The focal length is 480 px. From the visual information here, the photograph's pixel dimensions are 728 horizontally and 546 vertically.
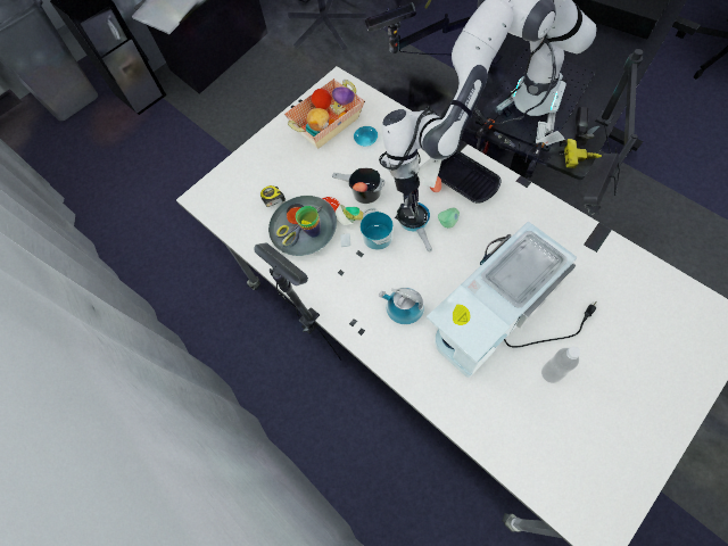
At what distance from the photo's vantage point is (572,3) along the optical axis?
4.728ft

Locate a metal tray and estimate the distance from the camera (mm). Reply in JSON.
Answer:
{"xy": [513, 270], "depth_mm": 1413}

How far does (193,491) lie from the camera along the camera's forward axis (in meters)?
0.777

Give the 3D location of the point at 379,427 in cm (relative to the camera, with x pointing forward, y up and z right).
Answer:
(218.6, -69.8, 7.0)

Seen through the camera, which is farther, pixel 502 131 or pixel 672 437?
pixel 502 131

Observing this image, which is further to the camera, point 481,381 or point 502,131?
point 502,131

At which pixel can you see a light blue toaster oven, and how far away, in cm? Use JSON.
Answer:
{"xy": [484, 325], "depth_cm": 133.0}

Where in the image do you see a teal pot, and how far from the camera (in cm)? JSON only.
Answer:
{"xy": [381, 224], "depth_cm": 173.7}

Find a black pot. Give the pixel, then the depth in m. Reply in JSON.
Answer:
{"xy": [357, 175], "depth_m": 1.783}

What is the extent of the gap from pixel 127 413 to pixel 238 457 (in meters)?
0.570

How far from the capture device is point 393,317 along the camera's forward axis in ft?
5.109

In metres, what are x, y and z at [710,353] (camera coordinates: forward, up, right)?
(1.458, -0.242, 1.046)

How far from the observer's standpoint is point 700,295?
1.540 m

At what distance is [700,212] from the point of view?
254.9 centimetres

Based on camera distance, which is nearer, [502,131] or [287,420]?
[502,131]

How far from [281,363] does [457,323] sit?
1.248m

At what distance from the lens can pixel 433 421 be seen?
143.0 centimetres

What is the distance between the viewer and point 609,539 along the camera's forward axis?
1.265 meters

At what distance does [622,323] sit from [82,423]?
4.856ft

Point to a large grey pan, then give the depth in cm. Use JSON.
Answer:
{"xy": [325, 233], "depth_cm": 172.8}

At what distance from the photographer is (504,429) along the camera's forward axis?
4.610 feet

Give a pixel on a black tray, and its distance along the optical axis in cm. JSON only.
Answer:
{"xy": [468, 181], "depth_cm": 179.8}

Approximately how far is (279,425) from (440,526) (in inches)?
32.18
